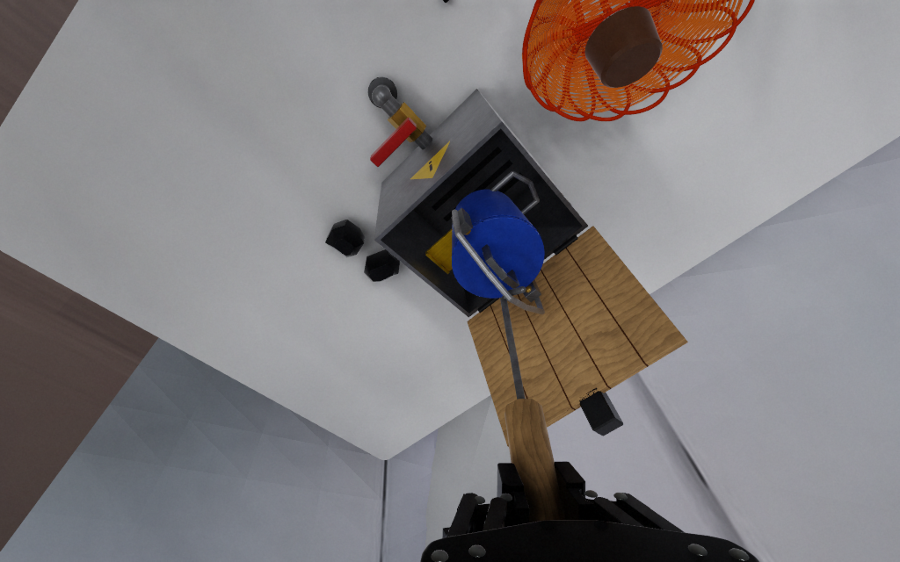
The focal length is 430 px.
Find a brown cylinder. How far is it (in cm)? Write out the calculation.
Position in the image: (608, 54)
Edge pixels: (606, 17), (644, 75)
Size in pixels = √((644 - 606)² + (75 - 17)²) = 69 px
Real size ≈ 5.8 cm
Distance from the camera = focal length × real size / size in pixels = 430 × 5.8 / 69 = 36.1 cm
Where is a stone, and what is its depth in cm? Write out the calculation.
Position in the image: (349, 241)
Edge pixels: (331, 228), (361, 248)
Size in pixels = √((361 - 331)² + (248 - 228)²) = 36 px
Real size ≈ 3.6 cm
Distance from the camera = focal length × real size / size in pixels = 430 × 3.6 / 36 = 43.0 cm
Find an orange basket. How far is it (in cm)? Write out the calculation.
Position in the image: (566, 36)
Edge pixels: (522, 60), (709, 60)
Size in pixels = 709 - 522 = 187 px
Real size ≈ 15.2 cm
Distance from the camera = focal length × real size / size in pixels = 430 × 15.2 / 187 = 35.0 cm
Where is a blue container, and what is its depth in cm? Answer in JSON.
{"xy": [472, 210], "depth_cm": 30.8}
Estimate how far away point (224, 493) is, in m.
0.555
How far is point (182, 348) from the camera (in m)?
0.526
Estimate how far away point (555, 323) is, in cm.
31.6
